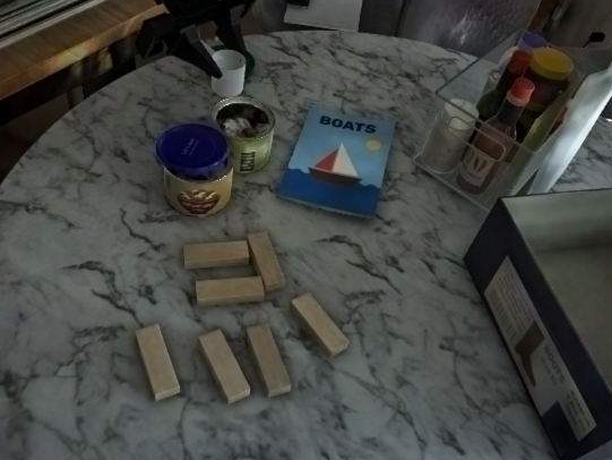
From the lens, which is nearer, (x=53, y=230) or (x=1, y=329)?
(x=1, y=329)

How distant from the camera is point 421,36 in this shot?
1359 millimetres

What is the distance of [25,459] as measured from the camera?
0.54 m

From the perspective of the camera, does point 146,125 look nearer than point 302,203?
No

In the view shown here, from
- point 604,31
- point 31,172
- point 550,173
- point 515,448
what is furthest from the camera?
point 604,31

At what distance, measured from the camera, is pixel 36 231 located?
0.69 meters

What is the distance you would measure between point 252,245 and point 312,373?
6.62 inches

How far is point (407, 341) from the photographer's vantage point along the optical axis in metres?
0.68

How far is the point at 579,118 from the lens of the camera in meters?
0.73

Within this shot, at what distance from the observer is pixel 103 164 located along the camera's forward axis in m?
0.78

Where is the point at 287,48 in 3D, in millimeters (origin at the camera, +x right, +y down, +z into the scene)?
(-31, -305, 999)

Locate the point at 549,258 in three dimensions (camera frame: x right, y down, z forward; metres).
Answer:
(0.318, 0.038, 0.789)

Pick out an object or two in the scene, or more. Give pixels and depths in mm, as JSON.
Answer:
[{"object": "blue book", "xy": [355, 165], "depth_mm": 826}, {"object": "wooden block", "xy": [322, 337], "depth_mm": 651}, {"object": "green can", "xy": [252, 153], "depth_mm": 776}]

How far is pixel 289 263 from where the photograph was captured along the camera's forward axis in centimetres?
72.4

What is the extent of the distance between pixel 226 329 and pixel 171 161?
209 millimetres

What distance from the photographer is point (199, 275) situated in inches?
27.27

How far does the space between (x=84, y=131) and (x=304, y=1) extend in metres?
0.97

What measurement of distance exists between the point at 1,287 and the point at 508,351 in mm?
567
